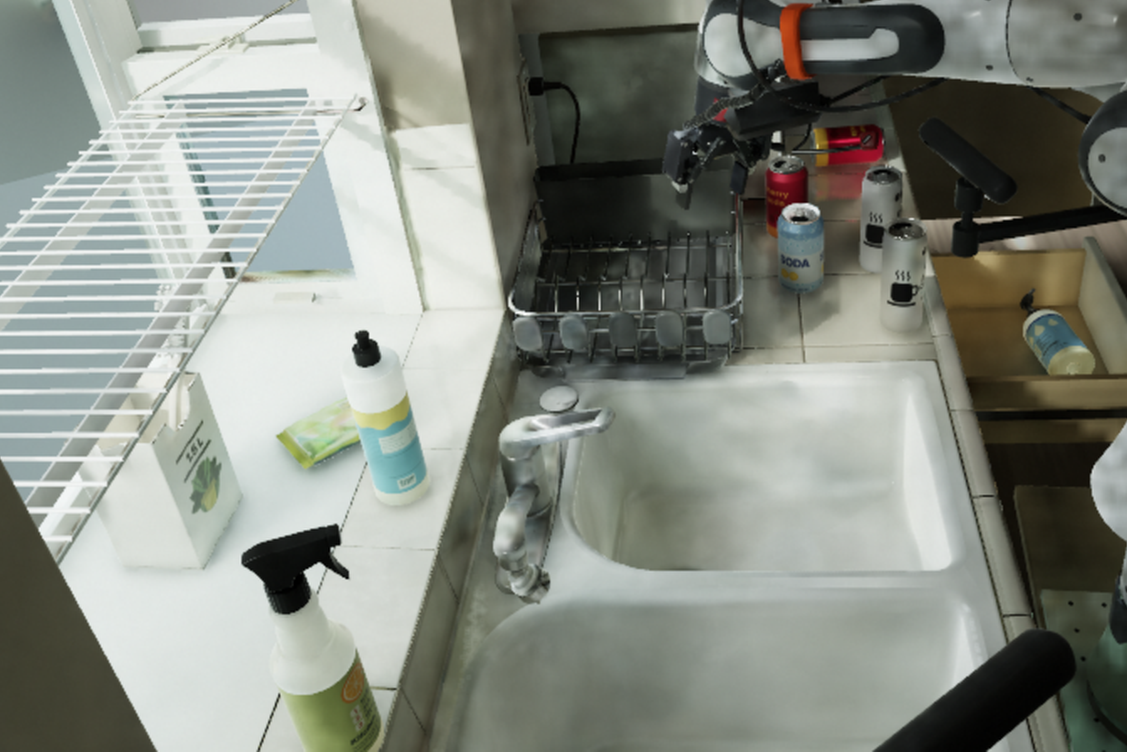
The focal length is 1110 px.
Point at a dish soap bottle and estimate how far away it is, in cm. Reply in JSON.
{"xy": [376, 390], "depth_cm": 111.9}
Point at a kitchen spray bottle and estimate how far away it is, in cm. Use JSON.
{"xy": [327, 667], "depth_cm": 88.1}
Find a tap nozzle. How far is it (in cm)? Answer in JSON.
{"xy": [532, 583], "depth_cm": 103.4}
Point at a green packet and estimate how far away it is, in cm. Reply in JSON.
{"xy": [306, 445], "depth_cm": 126.9}
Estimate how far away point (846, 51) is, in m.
1.004
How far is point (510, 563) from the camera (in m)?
1.014
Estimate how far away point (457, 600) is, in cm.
119.1
